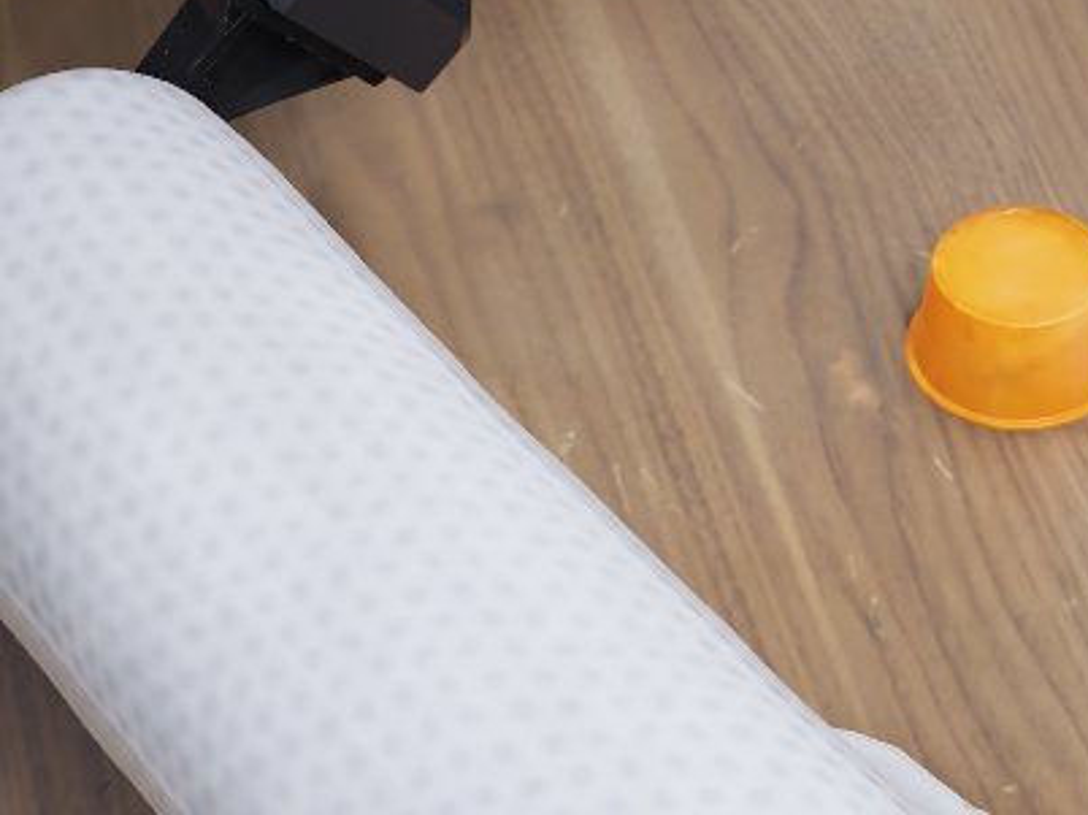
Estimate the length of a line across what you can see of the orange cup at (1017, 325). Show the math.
True span: about 6.3 cm
Opposite edges: (1017, 206), (1017, 429)
Apparent span = 429 - 206 = 223 px
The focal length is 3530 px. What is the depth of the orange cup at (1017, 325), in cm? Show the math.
Distance = focal length * true span / apparent span = 3530 * 6.3 / 223 = 99.7 cm
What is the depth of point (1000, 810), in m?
0.86
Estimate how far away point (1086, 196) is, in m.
1.02
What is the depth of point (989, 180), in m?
1.02
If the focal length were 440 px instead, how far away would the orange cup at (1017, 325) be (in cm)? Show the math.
Distance = focal length * true span / apparent span = 440 * 6.3 / 223 = 12.4 cm
